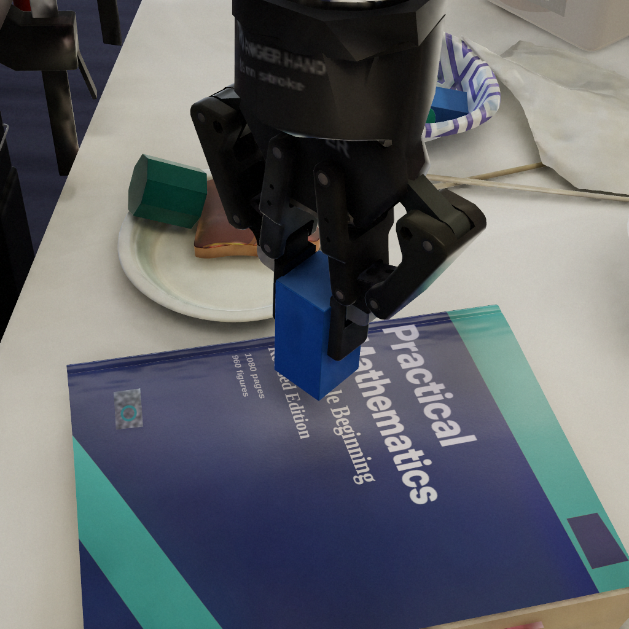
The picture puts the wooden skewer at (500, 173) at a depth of 70.1 cm.
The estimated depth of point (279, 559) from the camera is 42.8 cm.
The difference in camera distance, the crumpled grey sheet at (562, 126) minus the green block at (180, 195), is 11.5 cm.
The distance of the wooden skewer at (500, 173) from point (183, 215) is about 23.5 cm.
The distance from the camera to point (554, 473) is 46.6 cm.
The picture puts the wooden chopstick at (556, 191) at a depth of 68.6 cm.
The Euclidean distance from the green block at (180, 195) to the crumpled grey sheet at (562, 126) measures 30.0 cm.
